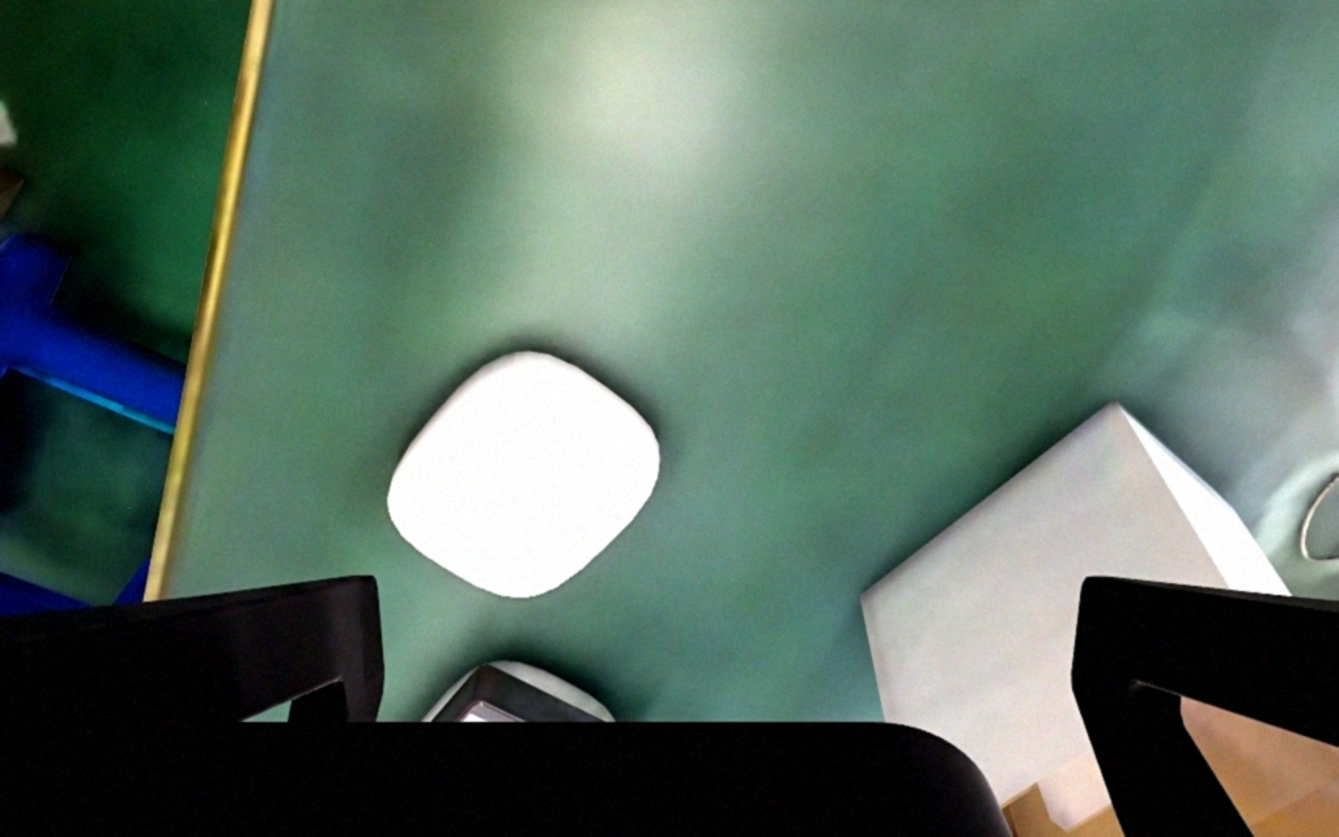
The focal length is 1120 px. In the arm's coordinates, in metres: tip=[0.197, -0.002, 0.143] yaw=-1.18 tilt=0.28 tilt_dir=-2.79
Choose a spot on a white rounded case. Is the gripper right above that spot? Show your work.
White rounded case: at (540, 491)
Spot straight below the gripper: (702, 119)
Gap right in the image ≈ -0.046 m
Gap up in the image ≈ -0.103 m
Image right, in the arm's axes = (cos(yaw), sin(yaw)) = (cos(-1.18), sin(-1.18)) = (0.381, -0.925)
Image up, in the arm's axes = (-sin(yaw), cos(yaw)) = (0.925, 0.381)
Move = gap right * image right + gap up * image up = -0.046 * (0.381, -0.925) + (-0.103) * (0.925, 0.381) = (-0.113, 0.003) m
New position = tip + move = (0.197, -0.002) + (-0.113, 0.003) = (0.084, 0.001) m
Distance to move = sqrt((-0.113)^2 + 0.003^2) = 0.113 m
Lined up (within 0.02 m)? 0.113 >= 0.02, so no
